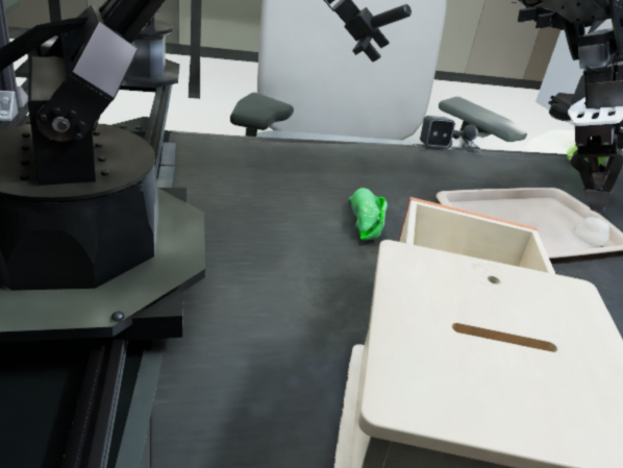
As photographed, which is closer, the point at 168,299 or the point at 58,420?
the point at 58,420

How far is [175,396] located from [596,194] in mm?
479

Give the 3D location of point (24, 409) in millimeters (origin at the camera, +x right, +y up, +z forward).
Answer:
(-179, -109, 340)

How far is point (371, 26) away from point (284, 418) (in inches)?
31.30

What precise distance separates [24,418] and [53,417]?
16 mm

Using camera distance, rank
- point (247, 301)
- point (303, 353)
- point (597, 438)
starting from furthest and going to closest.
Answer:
point (247, 301) > point (303, 353) > point (597, 438)

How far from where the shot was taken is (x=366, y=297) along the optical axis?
46.7 centimetres

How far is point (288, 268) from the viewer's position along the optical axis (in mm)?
489

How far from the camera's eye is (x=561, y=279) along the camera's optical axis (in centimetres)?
33.3

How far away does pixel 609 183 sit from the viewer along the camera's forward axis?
529mm

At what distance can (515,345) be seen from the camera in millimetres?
275

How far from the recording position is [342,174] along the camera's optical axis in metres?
0.672

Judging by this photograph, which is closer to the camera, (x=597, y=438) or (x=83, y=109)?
(x=597, y=438)

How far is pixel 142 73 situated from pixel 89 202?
53.2cm

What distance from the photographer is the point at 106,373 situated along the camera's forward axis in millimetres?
345

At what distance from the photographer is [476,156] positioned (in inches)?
31.08

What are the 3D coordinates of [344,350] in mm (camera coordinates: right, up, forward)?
(28, -92, 410)
